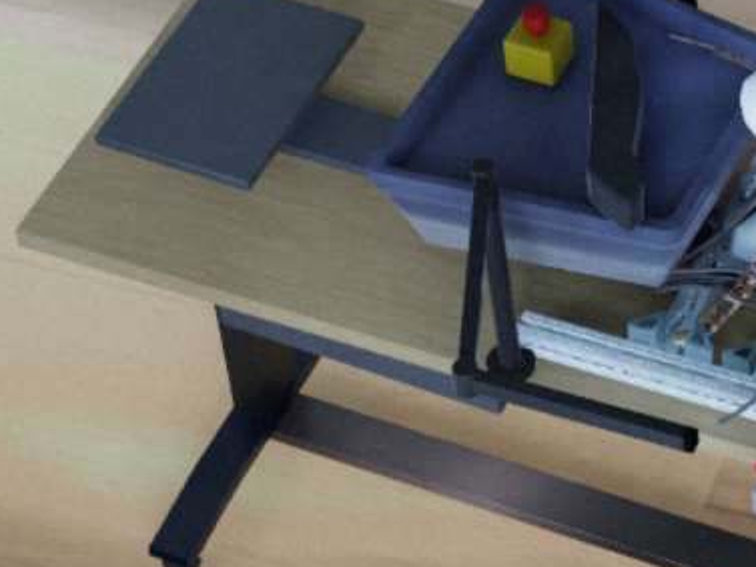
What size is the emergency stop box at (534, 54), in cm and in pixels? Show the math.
Physical size ≈ 9.1 cm
Edges: (520, 78), (556, 18)
Size in the image = sqrt((556 - 520)^2 + (78 - 18)^2) = 70 px
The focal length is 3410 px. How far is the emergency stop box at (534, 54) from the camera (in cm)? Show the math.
Depth = focal length * physical size / size in the image = 3410 * 9.1 / 70 = 443.3 cm
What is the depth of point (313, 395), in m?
5.337
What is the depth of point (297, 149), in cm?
461.5
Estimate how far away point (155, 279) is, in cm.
451.7
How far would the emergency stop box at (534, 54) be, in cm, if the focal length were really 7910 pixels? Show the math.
Depth = focal length * physical size / size in the image = 7910 * 9.1 / 70 = 1028.3 cm
